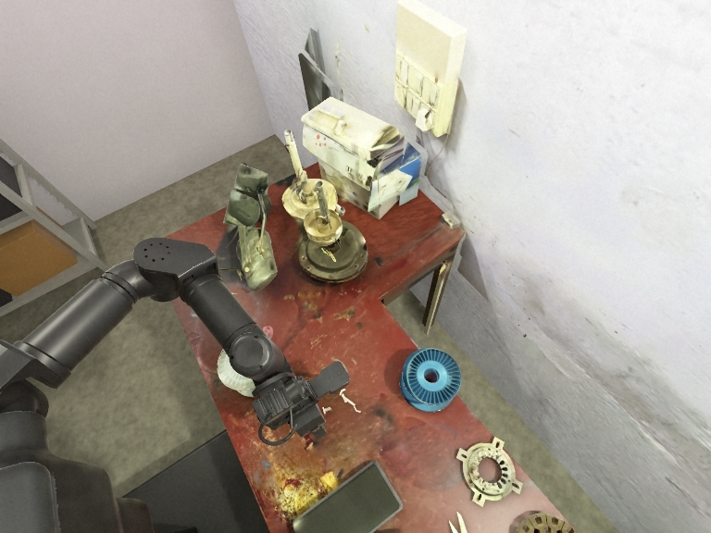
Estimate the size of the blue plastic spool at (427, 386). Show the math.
True size ≈ 15.8 cm
Edge pixels: (420, 410), (440, 350)
Size in the image = sqrt((440 - 420)^2 + (410 - 350)^2) = 63 px
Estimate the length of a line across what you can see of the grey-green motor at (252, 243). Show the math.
True size ≈ 10.2 cm
Edge pixels: (236, 247), (271, 240)
Size in the image = sqrt((271 - 236)^2 + (247 - 240)^2) = 36 px
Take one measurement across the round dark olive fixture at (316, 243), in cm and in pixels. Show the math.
True size ≈ 18.6 cm
Edge pixels: (299, 257), (347, 221)
Size in the image = sqrt((347 - 299)^2 + (257 - 221)^2) = 60 px
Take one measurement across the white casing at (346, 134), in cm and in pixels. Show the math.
True size ≈ 17.7 cm
Edge pixels: (328, 165), (361, 111)
Size in the image = sqrt((361 - 328)^2 + (165 - 111)^2) = 63 px
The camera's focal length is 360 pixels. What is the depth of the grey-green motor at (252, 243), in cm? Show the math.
Distance from the camera = focal length * true size / size in the image = 360 * 10.2 / 36 = 102.0 cm
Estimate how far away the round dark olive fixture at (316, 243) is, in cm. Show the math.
Distance from the camera = focal length * true size / size in the image = 360 * 18.6 / 60 = 111.6 cm
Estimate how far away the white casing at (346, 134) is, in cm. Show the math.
Distance from the camera = focal length * true size / size in the image = 360 * 17.7 / 63 = 101.1 cm
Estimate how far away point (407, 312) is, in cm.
181.8
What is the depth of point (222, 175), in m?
2.398
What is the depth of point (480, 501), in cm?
77.6
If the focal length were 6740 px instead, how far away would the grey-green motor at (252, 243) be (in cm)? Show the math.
Distance from the camera = focal length * true size / size in the image = 6740 * 10.2 / 36 = 1909.7 cm
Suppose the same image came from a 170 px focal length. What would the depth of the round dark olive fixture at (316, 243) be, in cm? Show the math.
Distance from the camera = focal length * true size / size in the image = 170 * 18.6 / 60 = 52.7 cm
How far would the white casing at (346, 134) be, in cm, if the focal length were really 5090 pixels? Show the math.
Distance from the camera = focal length * true size / size in the image = 5090 * 17.7 / 63 = 1430.0 cm
